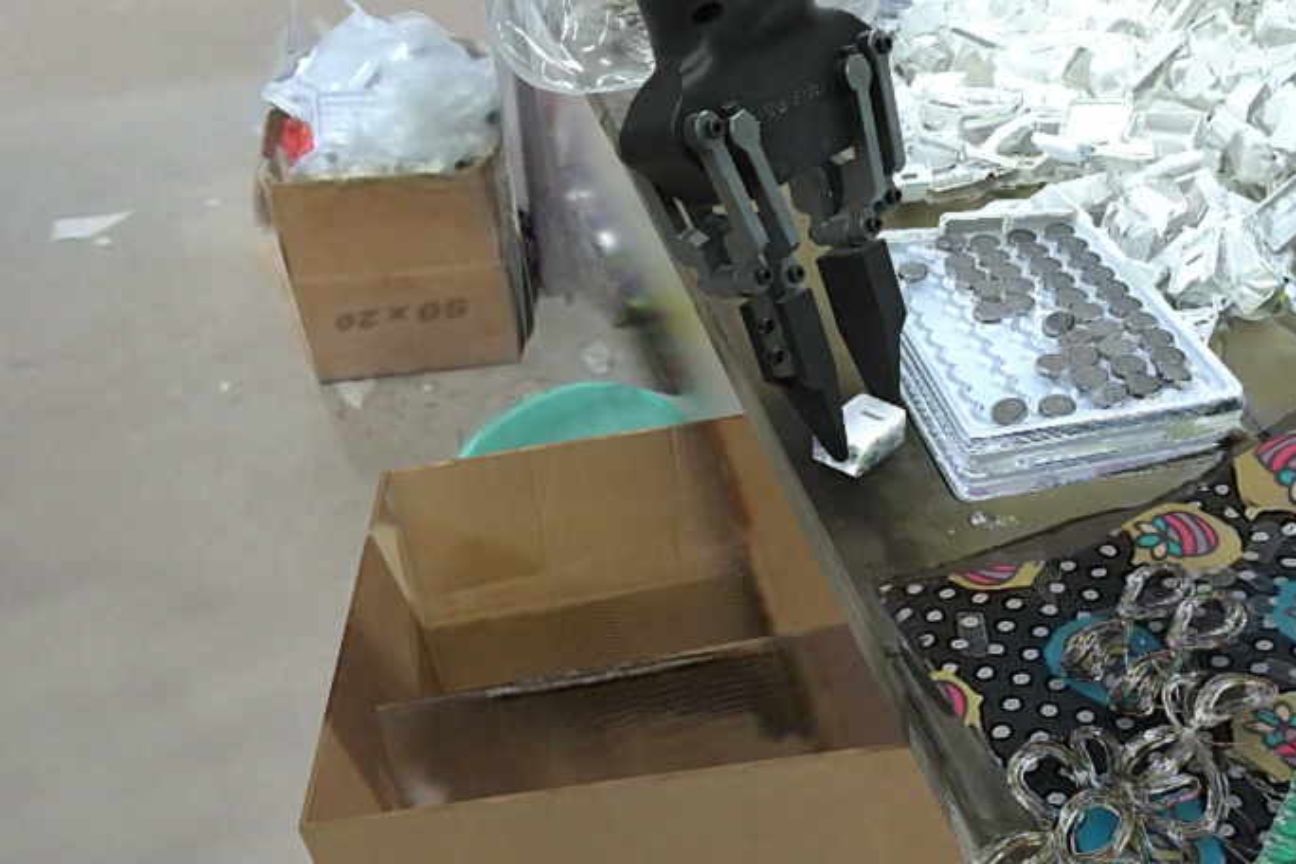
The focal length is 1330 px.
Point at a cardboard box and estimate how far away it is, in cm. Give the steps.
Pixel: (387, 306)
Opposite edges: (367, 44), (414, 375)
Size in the image = sqrt((414 - 367)**2 + (375 - 44)**2) = 334 px
True size ~ 43.3 cm
Depth = focal length * true size / size in the image = 1330 * 43.3 / 334 = 172.4 cm
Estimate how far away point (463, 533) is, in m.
1.163
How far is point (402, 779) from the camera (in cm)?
94.9
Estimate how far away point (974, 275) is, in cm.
48.1
